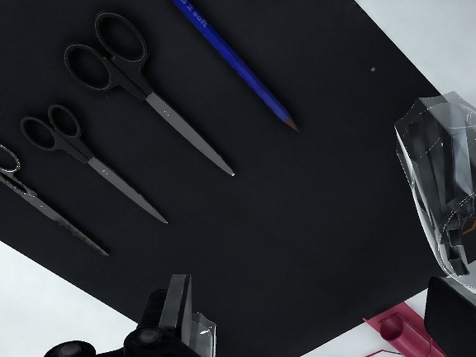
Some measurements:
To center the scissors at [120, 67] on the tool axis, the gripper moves 10 centimetres left and 9 centimetres up.
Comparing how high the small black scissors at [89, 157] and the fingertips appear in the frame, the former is higher.
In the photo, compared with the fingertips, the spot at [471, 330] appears lower.
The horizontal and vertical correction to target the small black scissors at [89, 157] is 14 centimetres left and 2 centimetres up.
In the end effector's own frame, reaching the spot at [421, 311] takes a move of 17 centimetres right, 14 centimetres down and 22 centimetres forward.
